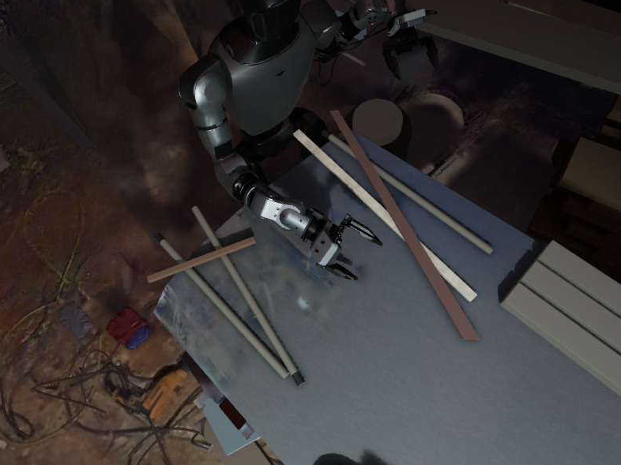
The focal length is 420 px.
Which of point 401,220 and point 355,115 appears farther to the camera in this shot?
point 355,115

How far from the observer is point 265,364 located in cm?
84.8

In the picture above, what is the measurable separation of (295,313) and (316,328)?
5.3 centimetres

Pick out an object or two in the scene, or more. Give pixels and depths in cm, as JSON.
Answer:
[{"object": "pale dowel", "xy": [190, 271], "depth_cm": 92.1}, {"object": "white lath", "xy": [325, 159], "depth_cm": 101.3}, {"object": "dusty-pink strip", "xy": [470, 331], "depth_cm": 82.7}]

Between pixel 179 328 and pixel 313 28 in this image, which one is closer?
pixel 313 28

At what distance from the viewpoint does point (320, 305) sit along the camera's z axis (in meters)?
0.885

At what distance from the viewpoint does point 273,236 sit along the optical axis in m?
0.956

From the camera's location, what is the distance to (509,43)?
110.6cm

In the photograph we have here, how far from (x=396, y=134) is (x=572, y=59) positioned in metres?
0.555

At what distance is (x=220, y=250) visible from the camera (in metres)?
0.923

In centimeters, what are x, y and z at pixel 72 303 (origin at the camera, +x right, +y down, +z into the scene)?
(-95.7, 28.4, 168.1)

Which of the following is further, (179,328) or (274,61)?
(179,328)

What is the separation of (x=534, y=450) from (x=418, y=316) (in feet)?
0.928

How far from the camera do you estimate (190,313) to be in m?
0.901

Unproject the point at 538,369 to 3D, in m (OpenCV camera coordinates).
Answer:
(0.416, 0.249, 0.808)

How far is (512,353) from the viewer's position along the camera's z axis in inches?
32.37

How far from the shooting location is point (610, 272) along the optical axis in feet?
5.444

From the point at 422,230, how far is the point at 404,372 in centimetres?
29.9
